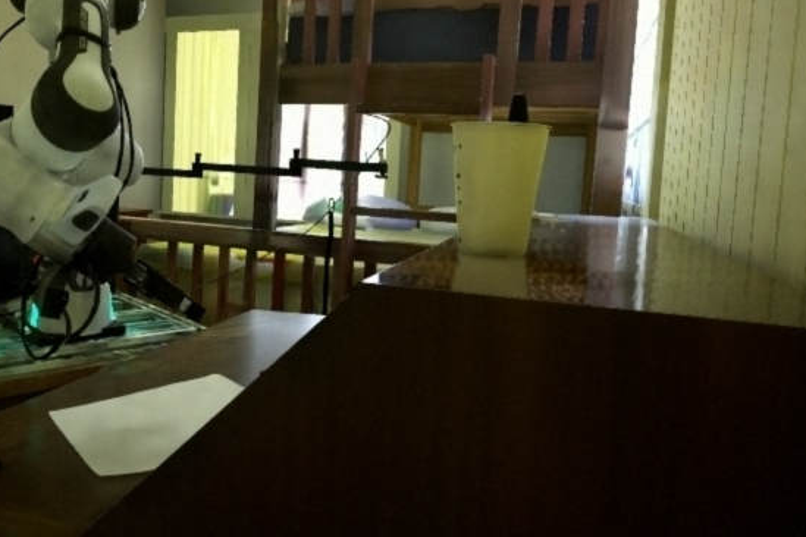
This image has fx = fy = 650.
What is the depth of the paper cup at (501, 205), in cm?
55.2
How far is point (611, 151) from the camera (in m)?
1.697
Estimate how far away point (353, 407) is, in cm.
40.2
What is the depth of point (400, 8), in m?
1.965
